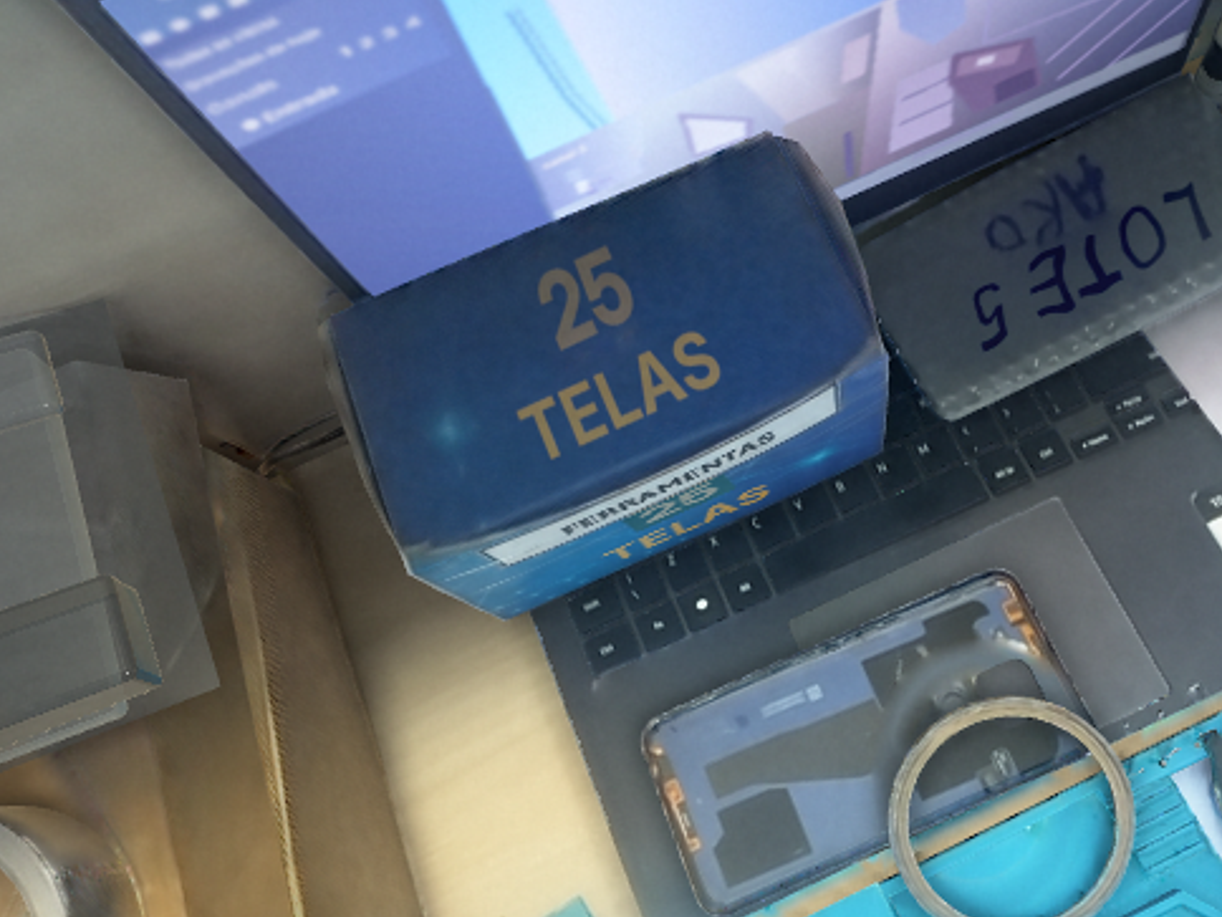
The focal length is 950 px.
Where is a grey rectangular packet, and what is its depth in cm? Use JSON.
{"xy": [1046, 279], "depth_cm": 40.1}
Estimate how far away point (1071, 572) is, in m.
0.374
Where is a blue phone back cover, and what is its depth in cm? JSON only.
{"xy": [756, 769], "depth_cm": 36.1}
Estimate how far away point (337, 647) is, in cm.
40.5
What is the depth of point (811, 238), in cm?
32.5
